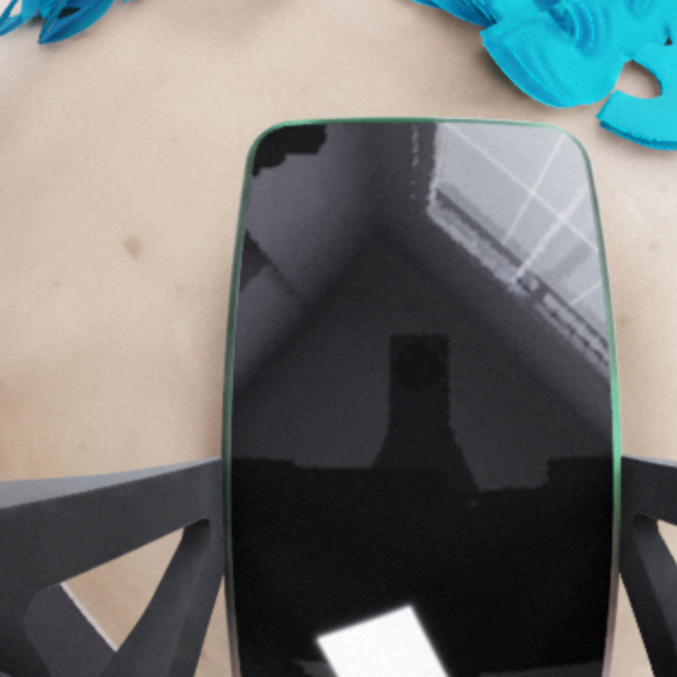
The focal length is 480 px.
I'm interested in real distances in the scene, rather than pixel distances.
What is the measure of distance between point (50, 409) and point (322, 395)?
106mm

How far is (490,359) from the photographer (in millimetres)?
87

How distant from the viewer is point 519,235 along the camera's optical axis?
3.56 inches

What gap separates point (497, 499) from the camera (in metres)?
0.082

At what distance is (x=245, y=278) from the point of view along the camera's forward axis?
0.097 meters

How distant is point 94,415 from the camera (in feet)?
0.449

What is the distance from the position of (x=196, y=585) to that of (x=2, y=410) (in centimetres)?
11.8

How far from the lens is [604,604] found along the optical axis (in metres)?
0.074

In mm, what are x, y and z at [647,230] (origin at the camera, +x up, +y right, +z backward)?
(33, 94, -124)

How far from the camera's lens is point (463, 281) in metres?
0.090

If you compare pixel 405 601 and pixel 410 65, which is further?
pixel 410 65

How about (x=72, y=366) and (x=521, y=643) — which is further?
(x=72, y=366)

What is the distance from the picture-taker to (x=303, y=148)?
0.101 m

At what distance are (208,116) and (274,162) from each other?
0.076m

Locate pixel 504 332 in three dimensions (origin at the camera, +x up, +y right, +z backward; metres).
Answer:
(0.001, 0.031, -0.087)

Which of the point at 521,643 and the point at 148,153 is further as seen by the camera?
the point at 148,153

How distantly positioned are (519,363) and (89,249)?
142 millimetres
